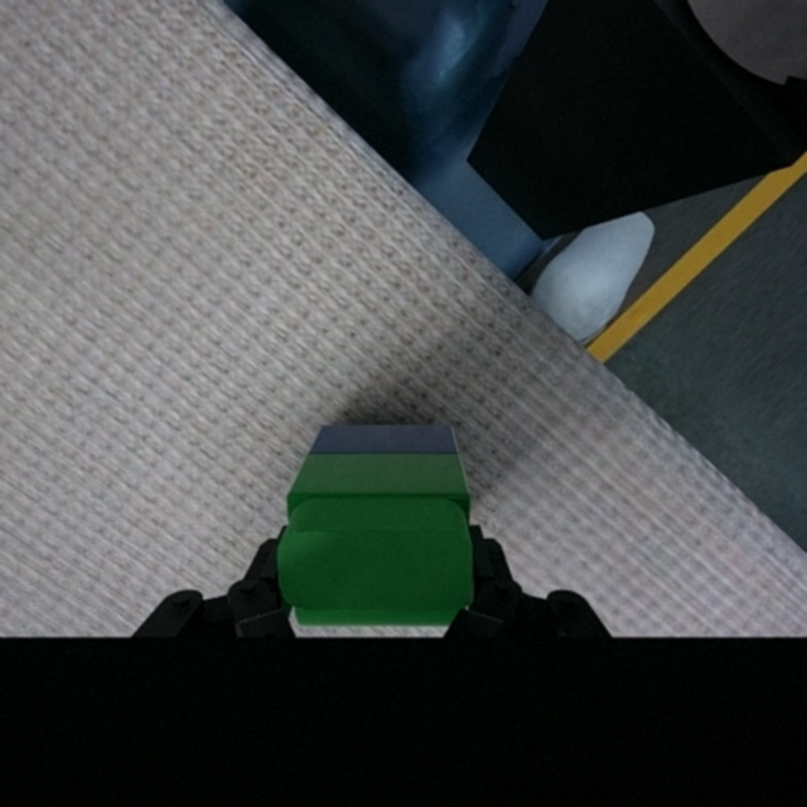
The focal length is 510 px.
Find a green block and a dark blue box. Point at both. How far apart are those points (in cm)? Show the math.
Green block: at (356, 568), depth ≈ 15.8 cm
Dark blue box: at (405, 443), depth ≈ 22.2 cm
Difference across the image ≈ 3.7 cm
Depth difference = 22.2 − 15.8 = 6.4 cm
Distance = √(difference across the image² + depth difference²) = √(3.7² + 6.4²) = 7.4 cm
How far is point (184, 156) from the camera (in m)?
0.234
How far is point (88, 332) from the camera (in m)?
0.254
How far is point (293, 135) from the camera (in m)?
0.231
